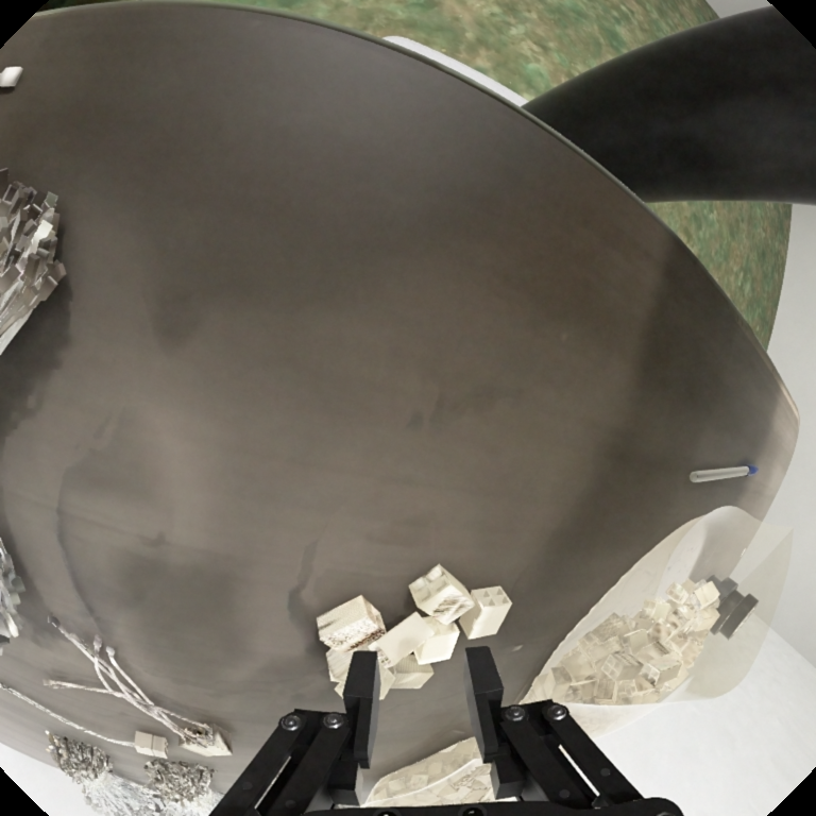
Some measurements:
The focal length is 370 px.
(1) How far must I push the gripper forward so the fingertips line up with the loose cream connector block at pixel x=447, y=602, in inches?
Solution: 2 in.
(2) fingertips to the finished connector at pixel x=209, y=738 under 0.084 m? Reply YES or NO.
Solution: NO.
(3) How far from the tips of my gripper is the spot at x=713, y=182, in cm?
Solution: 30 cm.
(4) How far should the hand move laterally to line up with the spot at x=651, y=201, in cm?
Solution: Right 19 cm.
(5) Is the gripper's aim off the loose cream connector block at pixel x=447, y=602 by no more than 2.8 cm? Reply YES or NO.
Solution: YES.
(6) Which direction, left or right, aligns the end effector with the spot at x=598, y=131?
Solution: Right.
